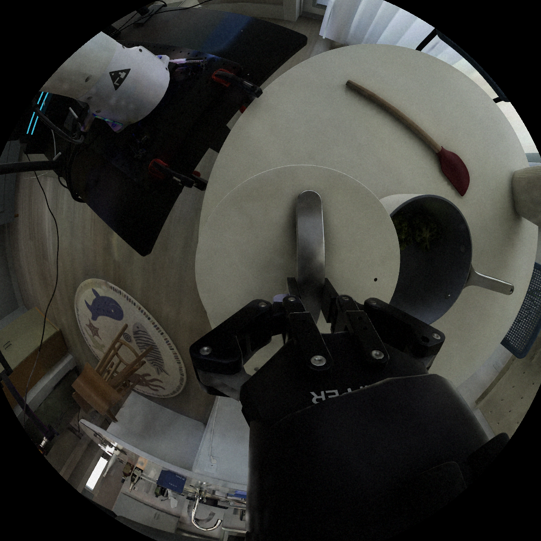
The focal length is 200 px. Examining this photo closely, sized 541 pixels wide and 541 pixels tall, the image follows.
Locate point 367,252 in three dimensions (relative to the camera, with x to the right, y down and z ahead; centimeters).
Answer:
(8.9, -1.7, 17.0)

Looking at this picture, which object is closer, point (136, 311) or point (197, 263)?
point (197, 263)

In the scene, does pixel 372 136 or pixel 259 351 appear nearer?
pixel 259 351

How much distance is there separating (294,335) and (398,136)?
386 mm

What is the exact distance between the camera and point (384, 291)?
0.604 feet

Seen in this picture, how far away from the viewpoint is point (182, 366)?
4.979 ft

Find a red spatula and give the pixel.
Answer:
(448, 159)

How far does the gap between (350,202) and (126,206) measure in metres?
0.442

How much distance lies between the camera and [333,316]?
0.131m

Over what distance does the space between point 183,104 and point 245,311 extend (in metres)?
0.396

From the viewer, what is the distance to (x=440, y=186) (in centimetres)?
27.3

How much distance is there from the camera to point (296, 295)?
135 mm

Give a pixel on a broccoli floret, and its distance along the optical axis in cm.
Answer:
(423, 232), 26.9 cm

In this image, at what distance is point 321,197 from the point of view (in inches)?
6.06

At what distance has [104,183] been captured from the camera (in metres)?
0.334

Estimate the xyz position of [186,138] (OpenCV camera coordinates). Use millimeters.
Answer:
(-154, -244, 294)

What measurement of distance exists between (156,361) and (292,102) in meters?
2.041

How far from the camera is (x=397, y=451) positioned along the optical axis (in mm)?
20

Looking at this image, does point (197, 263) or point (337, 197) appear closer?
point (337, 197)
